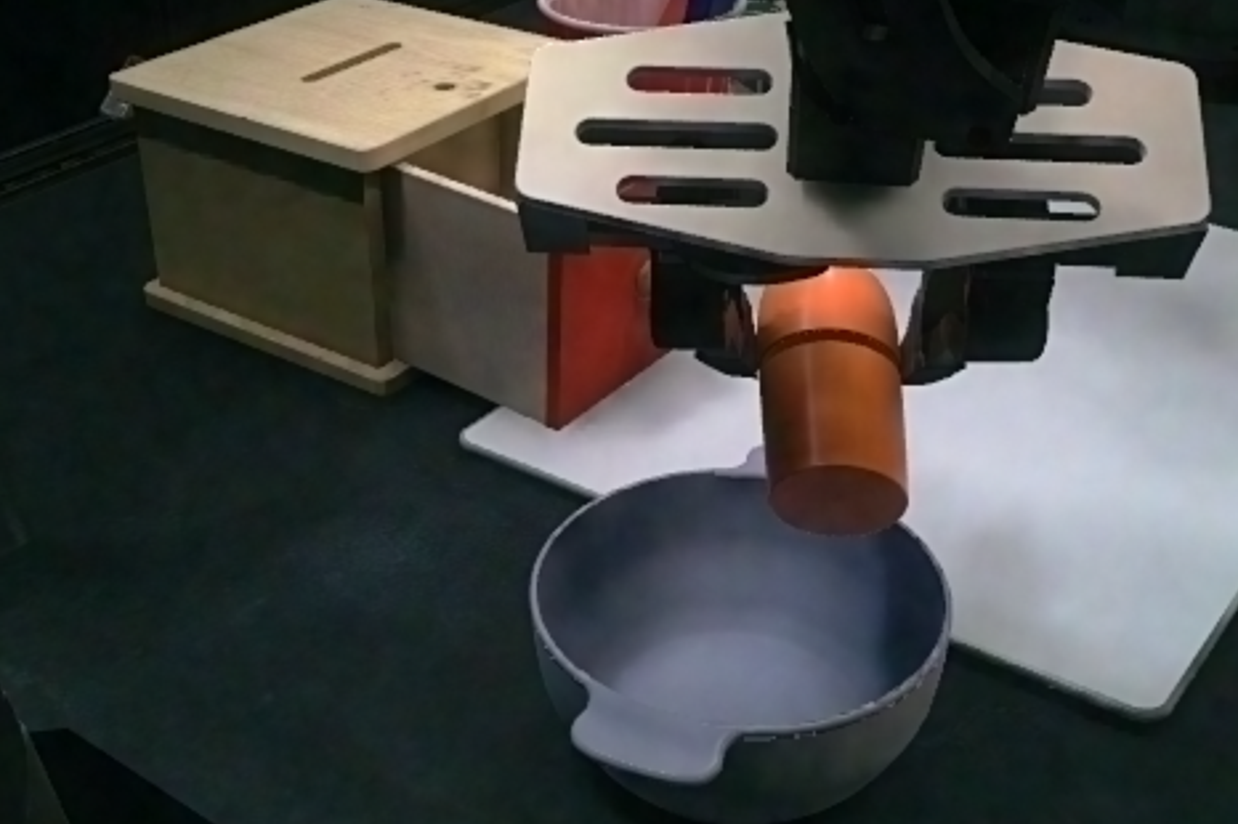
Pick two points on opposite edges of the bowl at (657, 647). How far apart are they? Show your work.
Actual span ≈ 12.1 cm
Edges: (548, 539), (913, 736)
Span in the image = √((913 − 548)² + (736 − 539)²) = 415 px
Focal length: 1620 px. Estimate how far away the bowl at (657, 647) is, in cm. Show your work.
Distance = focal length × actual span ÷ span in the image = 1620 × 12.1 ÷ 415 = 47.2 cm
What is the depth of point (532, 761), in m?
0.473
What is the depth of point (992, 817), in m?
0.451
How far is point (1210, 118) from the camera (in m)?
0.922
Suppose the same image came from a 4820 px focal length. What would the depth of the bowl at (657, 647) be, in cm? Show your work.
Distance = focal length × actual span ÷ span in the image = 4820 × 12.1 ÷ 415 = 140.5 cm
